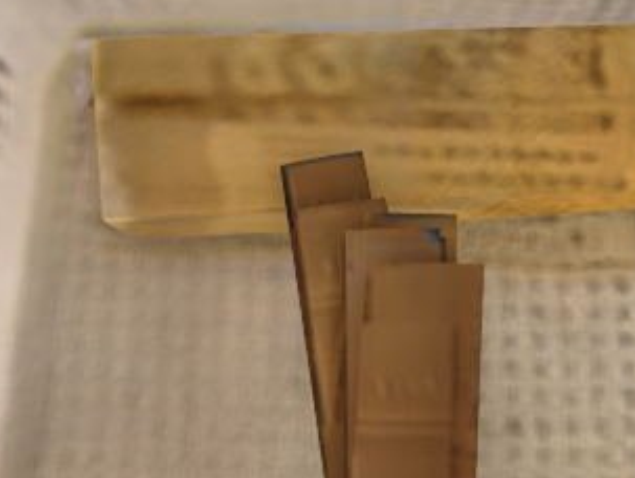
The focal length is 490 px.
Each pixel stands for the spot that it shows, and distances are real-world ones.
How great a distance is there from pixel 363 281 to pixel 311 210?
1.27 inches

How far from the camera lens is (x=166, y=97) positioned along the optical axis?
0.217 m

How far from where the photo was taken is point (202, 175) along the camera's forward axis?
0.203 meters

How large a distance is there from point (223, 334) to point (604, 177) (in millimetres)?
166

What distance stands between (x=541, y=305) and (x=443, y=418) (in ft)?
0.302

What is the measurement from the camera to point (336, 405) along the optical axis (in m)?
0.148

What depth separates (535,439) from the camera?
175 millimetres

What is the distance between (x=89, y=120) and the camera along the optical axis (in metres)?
0.257

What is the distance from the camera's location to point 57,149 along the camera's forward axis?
0.248 meters

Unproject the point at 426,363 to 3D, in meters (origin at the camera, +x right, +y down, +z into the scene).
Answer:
(0.033, 0.037, 0.134)

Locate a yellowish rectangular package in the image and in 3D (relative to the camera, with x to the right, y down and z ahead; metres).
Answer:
[302, 97], at (-0.003, -0.053, 0.208)

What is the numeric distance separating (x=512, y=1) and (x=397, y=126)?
7.7 centimetres

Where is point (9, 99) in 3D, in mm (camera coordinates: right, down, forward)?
(-120, -52, 228)

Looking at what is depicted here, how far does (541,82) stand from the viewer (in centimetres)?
19.4

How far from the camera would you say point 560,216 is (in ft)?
0.671
